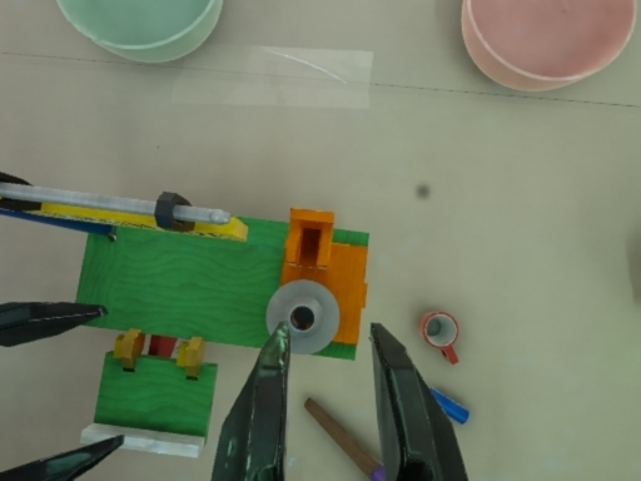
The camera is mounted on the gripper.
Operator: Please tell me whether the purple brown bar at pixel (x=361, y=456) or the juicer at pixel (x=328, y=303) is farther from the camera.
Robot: the purple brown bar
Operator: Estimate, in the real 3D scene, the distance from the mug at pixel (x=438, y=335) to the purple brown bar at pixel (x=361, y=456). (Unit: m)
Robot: ~0.114 m
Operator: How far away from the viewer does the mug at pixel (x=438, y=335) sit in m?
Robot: ~0.314 m
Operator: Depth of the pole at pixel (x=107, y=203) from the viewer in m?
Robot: ~0.126 m
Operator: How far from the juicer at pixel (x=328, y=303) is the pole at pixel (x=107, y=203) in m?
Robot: ~0.110 m
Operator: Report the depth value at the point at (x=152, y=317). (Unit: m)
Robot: ~0.241 m
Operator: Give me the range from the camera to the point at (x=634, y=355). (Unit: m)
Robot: ~0.320 m
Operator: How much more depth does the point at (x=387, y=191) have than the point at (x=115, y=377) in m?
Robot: ~0.095 m
